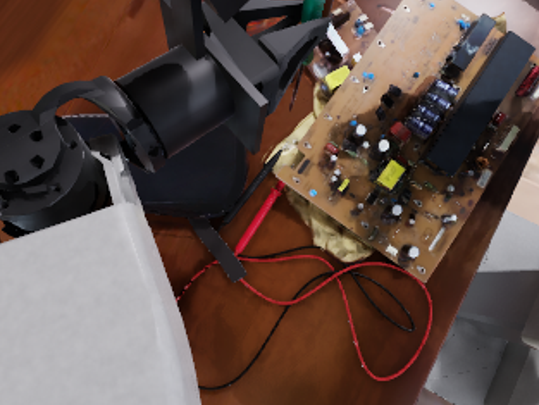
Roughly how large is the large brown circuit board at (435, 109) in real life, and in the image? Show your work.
True size ≈ 33.3 cm
Edges: (349, 230), (494, 27)
Size in the image = √((494 − 349)² + (230 − 27)²) = 249 px
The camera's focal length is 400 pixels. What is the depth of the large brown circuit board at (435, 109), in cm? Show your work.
Depth = focal length × true size ÷ size in the image = 400 × 33.3 ÷ 249 = 53.5 cm
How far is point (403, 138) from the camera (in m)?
0.489
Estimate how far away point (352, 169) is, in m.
0.499
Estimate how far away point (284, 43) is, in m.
0.253
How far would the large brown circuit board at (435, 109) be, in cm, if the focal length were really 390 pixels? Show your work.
Depth = focal length × true size ÷ size in the image = 390 × 33.3 ÷ 249 = 52.2 cm
